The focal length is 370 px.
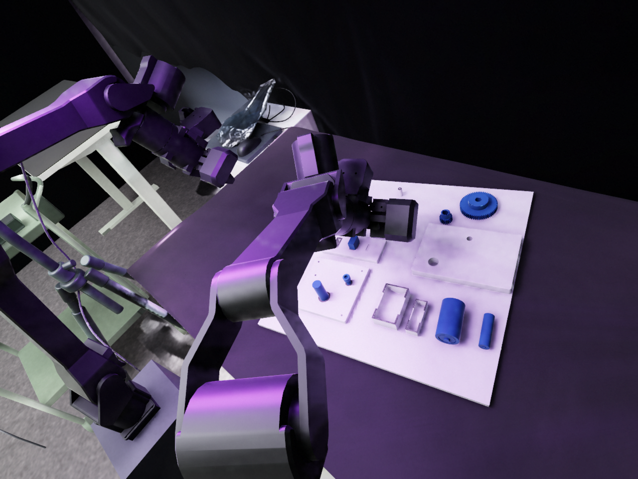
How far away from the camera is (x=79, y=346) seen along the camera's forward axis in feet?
1.666

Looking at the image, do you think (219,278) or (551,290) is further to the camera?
(551,290)

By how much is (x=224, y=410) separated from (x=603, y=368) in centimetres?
48.0

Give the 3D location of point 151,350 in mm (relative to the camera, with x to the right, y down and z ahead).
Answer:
(-834, 551, 1831)

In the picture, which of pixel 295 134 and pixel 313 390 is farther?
pixel 295 134

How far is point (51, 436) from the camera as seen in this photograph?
5.564 ft

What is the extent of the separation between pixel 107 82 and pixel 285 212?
329mm

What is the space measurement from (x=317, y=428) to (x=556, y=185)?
643mm

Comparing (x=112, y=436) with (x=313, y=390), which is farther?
(x=112, y=436)

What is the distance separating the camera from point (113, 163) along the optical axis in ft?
5.381

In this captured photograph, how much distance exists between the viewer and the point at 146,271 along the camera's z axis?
2.829 ft

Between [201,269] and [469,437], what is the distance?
0.593 meters

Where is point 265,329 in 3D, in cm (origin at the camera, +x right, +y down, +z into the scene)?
(-9.5, 16.0, 65.2)

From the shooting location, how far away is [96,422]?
532 millimetres

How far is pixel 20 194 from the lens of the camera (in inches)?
59.43

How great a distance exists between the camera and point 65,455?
1.607 metres

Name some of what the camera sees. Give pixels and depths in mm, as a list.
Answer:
- thin blue rod [486, 341]: 497 mm
- light stand [70, 283]: 763 mm
- crumpled silvery sheet [257, 109]: 1524 mm
- large blue cylinder [444, 327]: 510 mm
- computer mouse [242, 150]: 1454 mm

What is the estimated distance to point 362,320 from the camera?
1.951 feet
